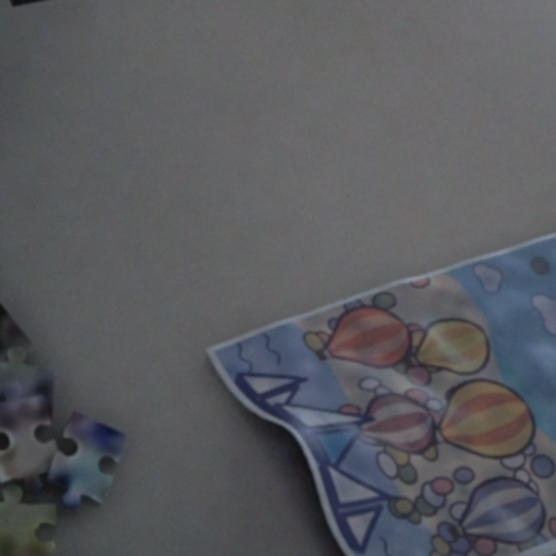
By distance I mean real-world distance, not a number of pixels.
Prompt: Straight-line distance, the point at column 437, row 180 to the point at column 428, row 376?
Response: 8 cm

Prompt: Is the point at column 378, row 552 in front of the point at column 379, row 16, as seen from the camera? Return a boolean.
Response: True

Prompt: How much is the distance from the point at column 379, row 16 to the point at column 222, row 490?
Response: 19 cm

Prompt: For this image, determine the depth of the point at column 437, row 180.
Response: 41 cm

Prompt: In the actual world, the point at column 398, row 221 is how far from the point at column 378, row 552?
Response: 11 cm

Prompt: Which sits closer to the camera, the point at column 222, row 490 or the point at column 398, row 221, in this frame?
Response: The point at column 222, row 490

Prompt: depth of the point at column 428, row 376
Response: 36 cm

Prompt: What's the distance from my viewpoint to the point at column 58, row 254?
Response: 35 cm

